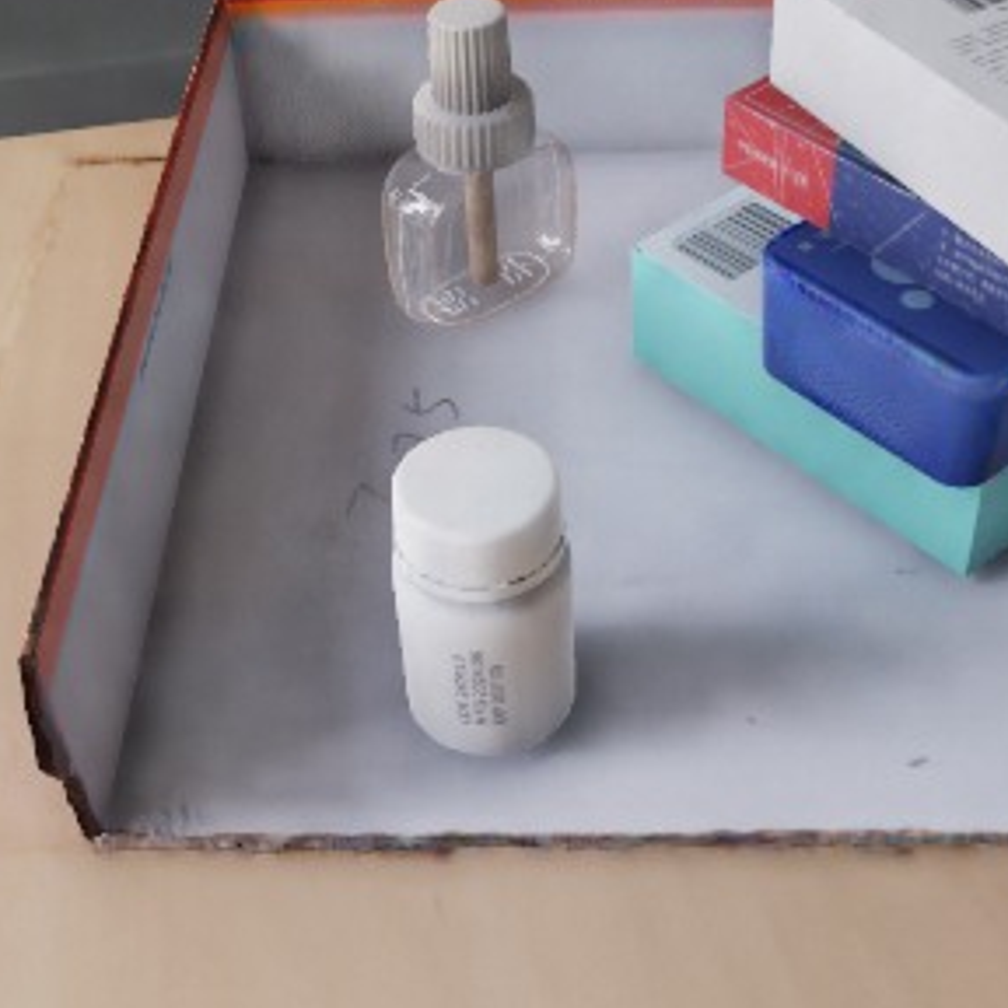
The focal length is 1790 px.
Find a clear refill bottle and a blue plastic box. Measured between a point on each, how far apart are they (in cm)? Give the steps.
Clear refill bottle: pixel (435, 246), depth ≈ 40.8 cm
Blue plastic box: pixel (827, 313), depth ≈ 34.1 cm
Gap across the image ≈ 8.1 cm
Depth gap = 40.8 - 34.1 = 6.7 cm
Straight-line distance = √(gap across the image² + depth gap²) = √(8.1² + 6.7²) = 10.5 cm
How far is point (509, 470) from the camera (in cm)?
31.1
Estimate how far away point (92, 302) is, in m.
0.452
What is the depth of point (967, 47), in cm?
31.6
